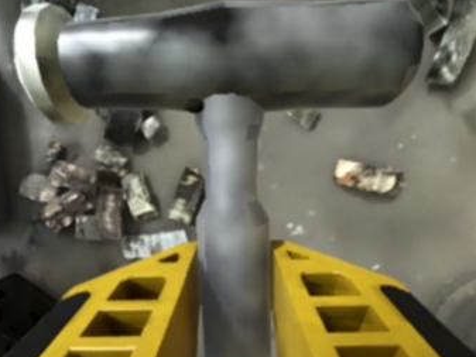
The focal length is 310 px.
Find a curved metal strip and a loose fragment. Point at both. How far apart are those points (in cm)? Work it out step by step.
Curved metal strip: at (469, 21), depth: about 21.2 cm
Loose fragment: at (34, 191), depth: about 25.2 cm
Offset across the image: about 34.4 cm
Depth offset = 25.2 - 21.2 = 4.0 cm
Total distance = sqrt(offset across the image^2 + depth offset^2) = sqrt(34.4^2 + 4.0^2) = 34.6 cm
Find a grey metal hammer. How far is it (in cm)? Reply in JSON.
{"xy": [216, 68], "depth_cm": 6.8}
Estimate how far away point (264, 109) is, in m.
0.079
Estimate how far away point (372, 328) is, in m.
0.060
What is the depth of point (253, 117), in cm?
7.6
